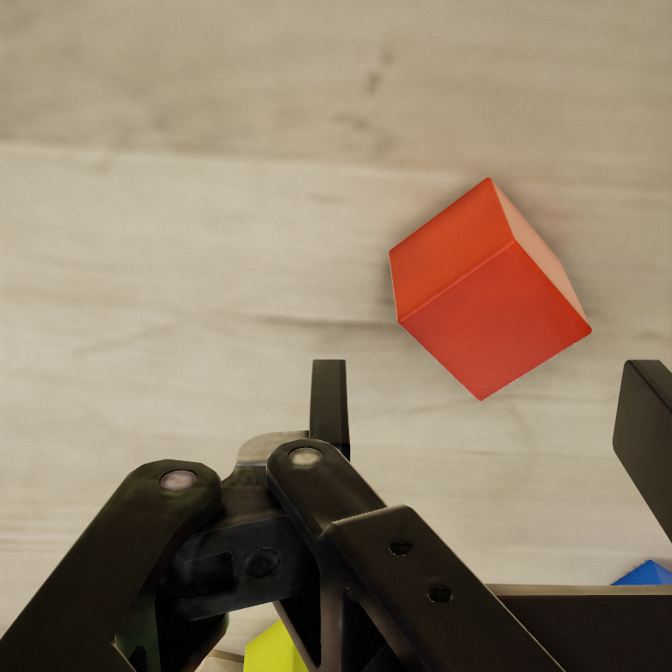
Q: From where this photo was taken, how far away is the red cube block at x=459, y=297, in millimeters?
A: Looks like 160 mm.
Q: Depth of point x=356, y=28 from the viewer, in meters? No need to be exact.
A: The depth is 0.16 m.
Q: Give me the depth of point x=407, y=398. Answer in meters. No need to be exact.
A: Roughly 0.21 m.
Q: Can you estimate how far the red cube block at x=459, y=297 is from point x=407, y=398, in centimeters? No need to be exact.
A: 6 cm or so.
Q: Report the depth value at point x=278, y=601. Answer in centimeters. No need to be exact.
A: Looks like 12 cm.
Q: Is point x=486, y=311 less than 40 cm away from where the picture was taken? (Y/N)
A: Y
